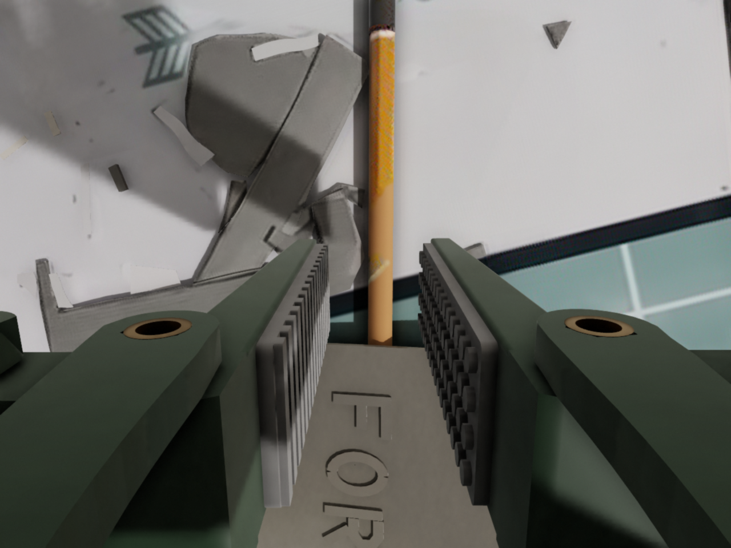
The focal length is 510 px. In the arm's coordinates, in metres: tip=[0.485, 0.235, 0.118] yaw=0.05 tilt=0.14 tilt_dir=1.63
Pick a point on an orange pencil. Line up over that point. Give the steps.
Orange pencil: at (379, 285)
Where the gripper would land: (373, 274)
Gap right in the picture ≈ 0.002 m
Gap up in the picture ≈ -0.003 m
Picture right, in the arm's axes = (cos(yaw), sin(yaw)) = (cos(0.05), sin(0.05)) = (0.999, 0.050)
Picture up, in the arm's axes = (-sin(yaw), cos(yaw)) = (-0.050, 0.999)
Move = gap right × picture right + gap up × picture up = 0.002 × (0.999, 0.050) + (-0.003) × (-0.050, 0.999) = (0.002, -0.003) m
New position = tip + move = (0.485, 0.235) + (0.002, -0.003) = (0.487, 0.232) m
Distance to move = √(0.002² + (-0.003)²) = 0.004 m
Lined up already (within 0.02 m)? 0.004 < 0.02, so yes
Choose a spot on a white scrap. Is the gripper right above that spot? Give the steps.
White scrap: at (157, 275)
Where the gripper would land: (373, 274)
Gap right in the picture ≈ -0.070 m
Gap up in the picture ≈ -0.001 m
Picture right, in the arm's axes = (cos(yaw), sin(yaw)) = (cos(0.05), sin(0.05)) = (0.999, 0.050)
Picture up, in the arm's axes = (-sin(yaw), cos(yaw)) = (-0.050, 0.999)
Move = gap right × picture right + gap up × picture up = -0.070 × (0.999, 0.050) + (-0.001) × (-0.050, 0.999) = (-0.070, -0.004) m
New position = tip + move = (0.485, 0.235) + (-0.070, -0.004) = (0.415, 0.231) m
Distance to move = √((-0.070)² + (-0.004)²) = 0.070 m
Lined up (within 0.02 m)? 0.070 ≥ 0.02, so no
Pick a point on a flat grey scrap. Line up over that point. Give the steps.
Flat grey scrap: at (242, 138)
Where the gripper would land: (373, 274)
Gap right in the picture ≈ -0.041 m
Gap up in the picture ≈ 0.042 m
Picture right, in the arm's axes = (cos(yaw), sin(yaw)) = (cos(0.05), sin(0.05)) = (0.999, 0.050)
Picture up, in the arm's axes = (-sin(yaw), cos(yaw)) = (-0.050, 0.999)
Move = gap right × picture right + gap up × picture up = -0.041 × (0.999, 0.050) + 0.042 × (-0.050, 0.999) = (-0.043, 0.040) m
New position = tip + move = (0.485, 0.235) + (-0.043, 0.040) = (0.442, 0.275) m
Distance to move = √((-0.043)² + 0.040²) = 0.059 m
Lined up already (within 0.02 m)? 0.059 ≥ 0.02, so no
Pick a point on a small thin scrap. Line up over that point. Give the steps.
Small thin scrap: at (195, 153)
Where the gripper would land: (373, 274)
Gap right in the picture ≈ -0.056 m
Gap up in the picture ≈ 0.038 m
Picture right, in the arm's axes = (cos(yaw), sin(yaw)) = (cos(0.05), sin(0.05)) = (0.999, 0.050)
Picture up, in the arm's axes = (-sin(yaw), cos(yaw)) = (-0.050, 0.999)
Move = gap right × picture right + gap up × picture up = -0.056 × (0.999, 0.050) + 0.038 × (-0.050, 0.999) = (-0.058, 0.035) m
New position = tip + move = (0.485, 0.235) + (-0.058, 0.035) = (0.427, 0.270) m
Distance to move = √((-0.058)² + 0.035²) = 0.068 m
Lined up already (within 0.02 m)? 0.068 ≥ 0.02, so no
